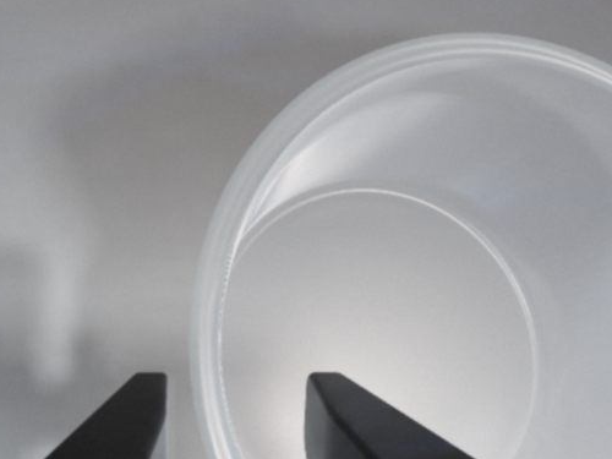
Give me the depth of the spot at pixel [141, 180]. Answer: 7.4 in from the camera.
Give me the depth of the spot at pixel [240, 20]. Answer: 8.0 in from the camera.
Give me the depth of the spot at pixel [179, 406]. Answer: 7.2 in from the camera.
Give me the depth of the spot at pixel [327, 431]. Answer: 3.7 in from the camera.
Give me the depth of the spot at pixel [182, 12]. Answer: 7.8 in from the camera.
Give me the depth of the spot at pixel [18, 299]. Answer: 6.9 in from the camera.
